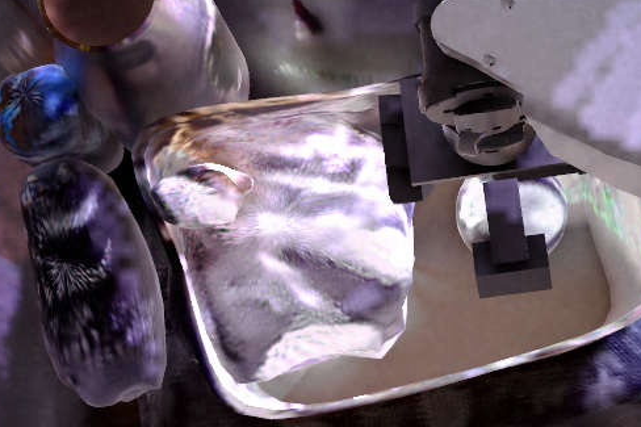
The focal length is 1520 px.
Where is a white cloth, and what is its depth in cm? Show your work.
Location: (272, 288)
Edges: (267, 123), (314, 365)
Span in the image = sqrt((314 - 267)**2 + (365 - 123)**2) = 247 px
True span ~ 17.5 cm
Depth = focal length * true span / span in the image = 1520 * 17.5 / 247 = 107.7 cm
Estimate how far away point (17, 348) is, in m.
1.154
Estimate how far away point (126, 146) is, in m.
1.150
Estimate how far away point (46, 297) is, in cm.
99.9
